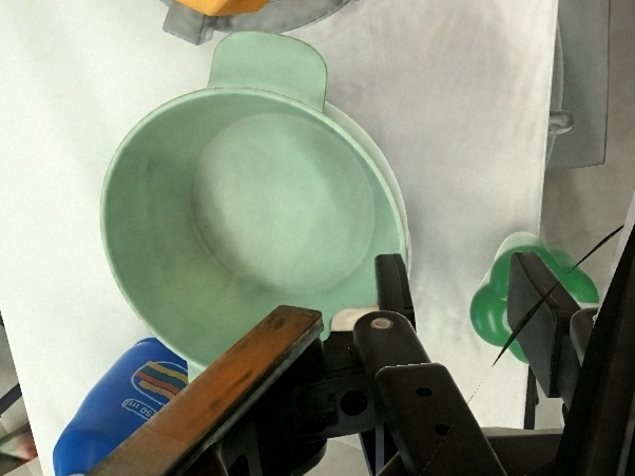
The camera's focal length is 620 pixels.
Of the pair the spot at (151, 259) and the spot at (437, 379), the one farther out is the spot at (151, 259).
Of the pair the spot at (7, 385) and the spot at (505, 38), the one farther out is the spot at (7, 385).
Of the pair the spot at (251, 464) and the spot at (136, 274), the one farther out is the spot at (136, 274).
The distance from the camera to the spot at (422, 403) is 93 millimeters.
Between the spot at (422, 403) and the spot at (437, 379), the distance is 7 millimeters.
